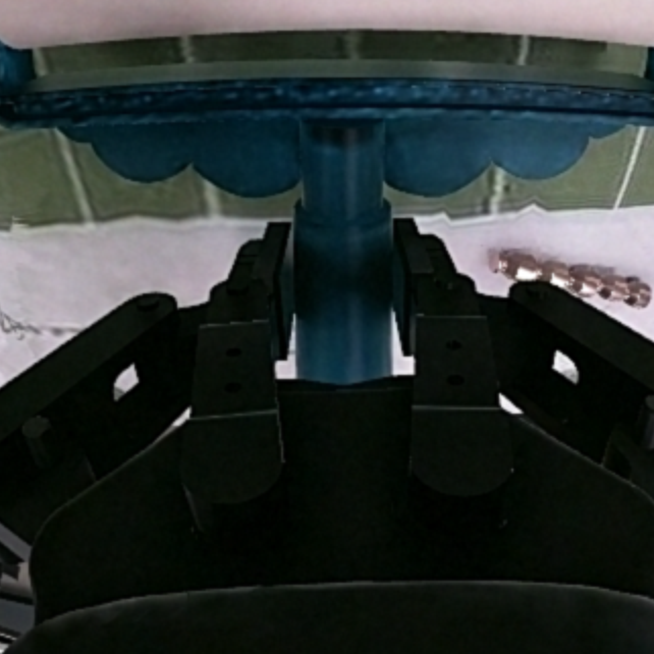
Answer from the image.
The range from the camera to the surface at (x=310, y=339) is 15 cm.
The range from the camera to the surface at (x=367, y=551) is 6 cm.
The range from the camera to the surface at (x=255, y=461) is 7 cm.
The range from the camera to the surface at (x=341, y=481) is 7 cm.
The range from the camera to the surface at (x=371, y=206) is 13 cm.
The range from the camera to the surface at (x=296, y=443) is 8 cm.
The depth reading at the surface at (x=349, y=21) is 10 cm.
